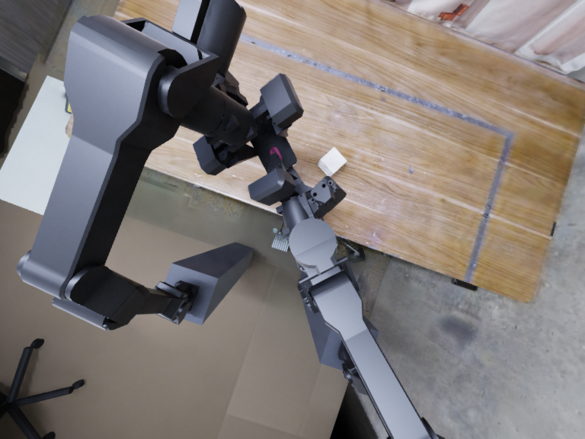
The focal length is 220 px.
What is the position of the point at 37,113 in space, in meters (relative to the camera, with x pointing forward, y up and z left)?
(1.161, 0.561, 1.355)

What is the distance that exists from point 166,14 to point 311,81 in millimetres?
473

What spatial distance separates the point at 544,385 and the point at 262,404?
4.829ft

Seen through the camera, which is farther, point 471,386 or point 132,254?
point 132,254

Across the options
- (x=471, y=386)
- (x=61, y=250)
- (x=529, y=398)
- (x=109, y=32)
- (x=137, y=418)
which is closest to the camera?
(x=109, y=32)

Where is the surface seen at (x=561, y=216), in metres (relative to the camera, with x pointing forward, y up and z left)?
(0.684, 0.008, -0.844)

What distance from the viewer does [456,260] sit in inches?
26.25

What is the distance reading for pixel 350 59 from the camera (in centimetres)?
67.1

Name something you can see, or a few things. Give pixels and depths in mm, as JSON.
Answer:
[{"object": "white cube", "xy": [329, 167], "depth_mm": 602}]

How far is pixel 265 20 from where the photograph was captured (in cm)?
66.2

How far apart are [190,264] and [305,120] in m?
0.56

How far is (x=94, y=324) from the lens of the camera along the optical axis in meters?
0.24

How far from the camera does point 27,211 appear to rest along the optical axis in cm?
143.0

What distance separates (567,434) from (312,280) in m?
0.80

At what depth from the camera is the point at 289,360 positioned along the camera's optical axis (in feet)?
4.86

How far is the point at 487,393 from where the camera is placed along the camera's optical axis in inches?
27.95

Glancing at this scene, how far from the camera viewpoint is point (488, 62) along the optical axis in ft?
2.28

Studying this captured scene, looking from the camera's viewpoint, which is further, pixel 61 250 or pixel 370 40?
pixel 370 40
